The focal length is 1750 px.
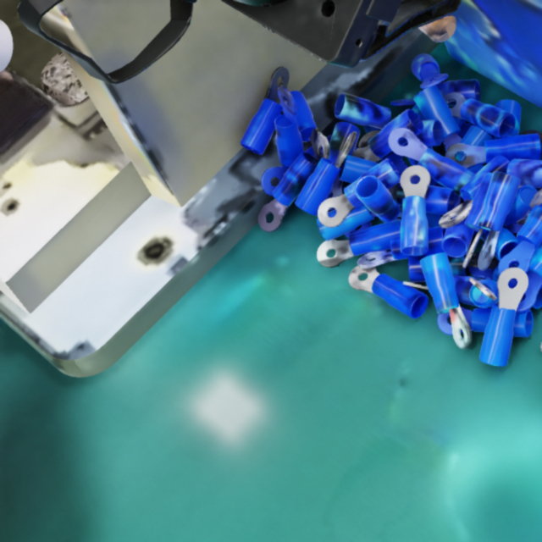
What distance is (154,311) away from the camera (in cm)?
82.3

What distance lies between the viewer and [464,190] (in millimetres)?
784

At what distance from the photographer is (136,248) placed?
0.84 meters

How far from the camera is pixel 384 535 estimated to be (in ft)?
2.40

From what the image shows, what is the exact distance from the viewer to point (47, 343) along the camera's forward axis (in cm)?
82.2

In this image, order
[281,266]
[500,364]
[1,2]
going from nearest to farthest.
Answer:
[500,364] < [281,266] < [1,2]

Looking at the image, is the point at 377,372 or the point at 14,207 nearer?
the point at 377,372

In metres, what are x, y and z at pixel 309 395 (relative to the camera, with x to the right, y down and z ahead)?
(0.017, 0.056, 0.779)

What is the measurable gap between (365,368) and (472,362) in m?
0.05

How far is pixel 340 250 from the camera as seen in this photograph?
32.04 inches

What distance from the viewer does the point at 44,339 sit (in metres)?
0.82

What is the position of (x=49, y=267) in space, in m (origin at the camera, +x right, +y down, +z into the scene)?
(-0.105, -0.002, 0.828)

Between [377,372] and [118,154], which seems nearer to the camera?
[377,372]

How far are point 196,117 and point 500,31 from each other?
146mm

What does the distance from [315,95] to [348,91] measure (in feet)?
0.06

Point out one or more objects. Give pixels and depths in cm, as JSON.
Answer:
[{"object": "blue connector", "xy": [261, 119], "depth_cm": 83.4}]

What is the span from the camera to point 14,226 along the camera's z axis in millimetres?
829

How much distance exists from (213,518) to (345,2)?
0.871 ft
